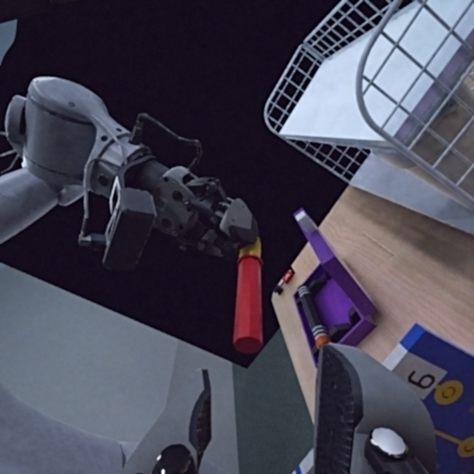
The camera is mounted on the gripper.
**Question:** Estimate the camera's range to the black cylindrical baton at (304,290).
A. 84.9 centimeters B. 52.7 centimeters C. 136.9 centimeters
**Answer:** B.

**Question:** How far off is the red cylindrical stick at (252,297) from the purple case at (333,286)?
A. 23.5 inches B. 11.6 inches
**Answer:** B.

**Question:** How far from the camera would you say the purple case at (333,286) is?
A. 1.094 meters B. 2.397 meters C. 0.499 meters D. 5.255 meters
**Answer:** C.

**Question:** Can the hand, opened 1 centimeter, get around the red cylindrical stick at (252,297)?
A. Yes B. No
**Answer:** B.

